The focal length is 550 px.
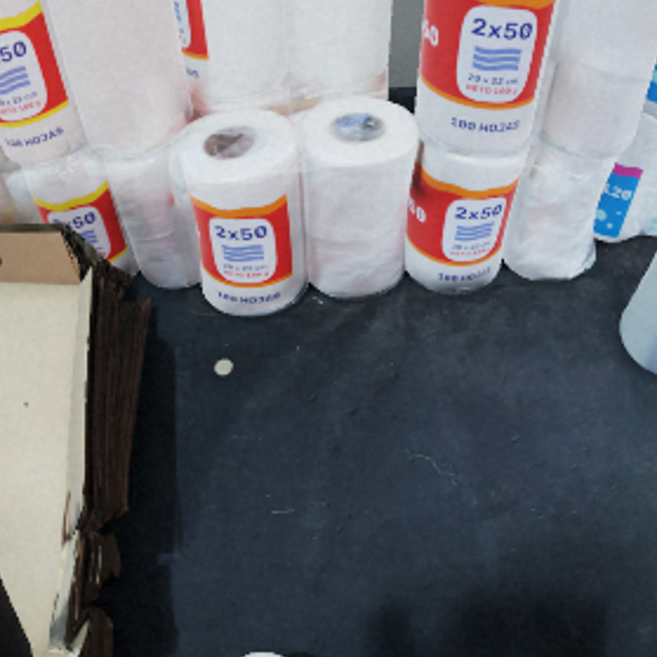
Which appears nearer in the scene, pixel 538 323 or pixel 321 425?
pixel 321 425

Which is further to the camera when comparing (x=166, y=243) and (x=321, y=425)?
(x=166, y=243)

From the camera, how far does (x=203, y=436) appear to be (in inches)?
19.66

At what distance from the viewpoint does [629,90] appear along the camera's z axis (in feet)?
1.258

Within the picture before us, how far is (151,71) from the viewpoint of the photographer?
1.308 ft

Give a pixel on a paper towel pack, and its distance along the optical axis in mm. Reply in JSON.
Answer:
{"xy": [486, 196], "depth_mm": 469}

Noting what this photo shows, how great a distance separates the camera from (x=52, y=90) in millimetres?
407

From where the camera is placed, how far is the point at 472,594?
1.337 feet

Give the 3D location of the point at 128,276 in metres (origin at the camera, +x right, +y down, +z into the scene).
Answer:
(-0.222, -0.053, 0.583)

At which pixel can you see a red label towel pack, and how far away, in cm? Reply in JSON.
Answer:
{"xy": [523, 34], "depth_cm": 34.7}

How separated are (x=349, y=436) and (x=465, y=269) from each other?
0.674 feet

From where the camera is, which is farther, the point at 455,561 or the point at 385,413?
the point at 385,413

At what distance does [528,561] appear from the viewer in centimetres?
41.9

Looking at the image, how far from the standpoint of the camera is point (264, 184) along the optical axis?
1.440 ft

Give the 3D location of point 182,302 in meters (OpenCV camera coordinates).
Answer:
(-0.159, -0.026, 0.589)

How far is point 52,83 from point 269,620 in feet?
1.564

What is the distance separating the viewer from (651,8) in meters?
0.318

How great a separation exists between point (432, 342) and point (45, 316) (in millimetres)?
366

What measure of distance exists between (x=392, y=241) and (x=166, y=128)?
24.2 cm
